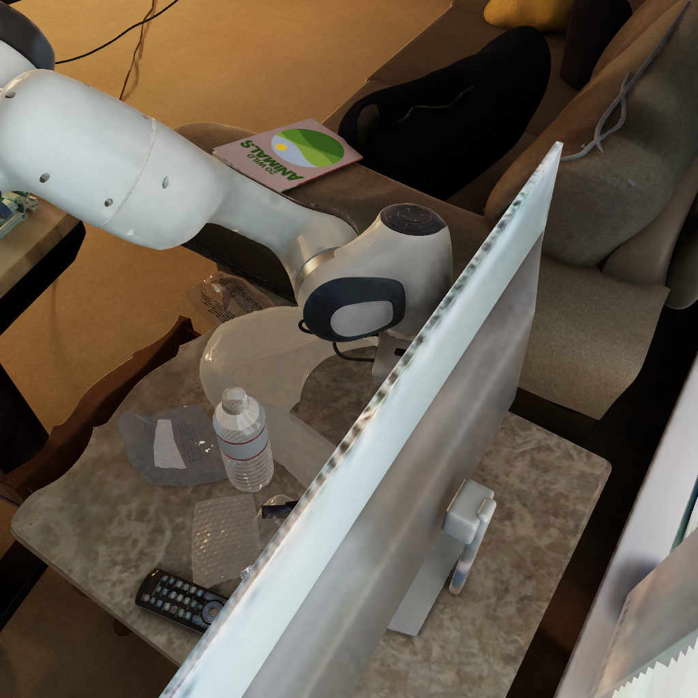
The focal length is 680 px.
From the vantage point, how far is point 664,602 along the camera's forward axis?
2.304 ft

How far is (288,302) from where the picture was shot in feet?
3.749

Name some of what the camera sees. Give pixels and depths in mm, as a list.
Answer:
- monitor [453, 390]: 632 mm
- clear plastic water bottle [252, 458]: 852 mm
- black remote control [195, 604]: 812 mm
- clear wrapper [172, 461]: 944 mm
- black elongated cushion [485, 102]: 1238 mm

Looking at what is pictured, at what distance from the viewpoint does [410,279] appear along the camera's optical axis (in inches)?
28.32

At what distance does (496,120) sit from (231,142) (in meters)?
0.501

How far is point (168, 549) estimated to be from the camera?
0.878 metres

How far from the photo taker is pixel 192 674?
1.227 ft

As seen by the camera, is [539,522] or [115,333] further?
[115,333]

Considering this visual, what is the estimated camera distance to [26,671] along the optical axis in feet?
4.249

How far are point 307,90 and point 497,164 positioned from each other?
1234 mm

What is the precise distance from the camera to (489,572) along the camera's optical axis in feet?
2.827

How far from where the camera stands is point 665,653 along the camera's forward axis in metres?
0.618

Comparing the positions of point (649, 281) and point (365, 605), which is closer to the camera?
point (365, 605)

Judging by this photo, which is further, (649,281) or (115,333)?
(115,333)

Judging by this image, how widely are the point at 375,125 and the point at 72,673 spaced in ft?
3.811

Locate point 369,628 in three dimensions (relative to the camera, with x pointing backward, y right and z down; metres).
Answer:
(-0.613, 0.019, 0.253)

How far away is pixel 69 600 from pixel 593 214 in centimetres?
122.5

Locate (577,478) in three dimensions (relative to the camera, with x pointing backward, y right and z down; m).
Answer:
(-0.944, 0.318, 0.181)
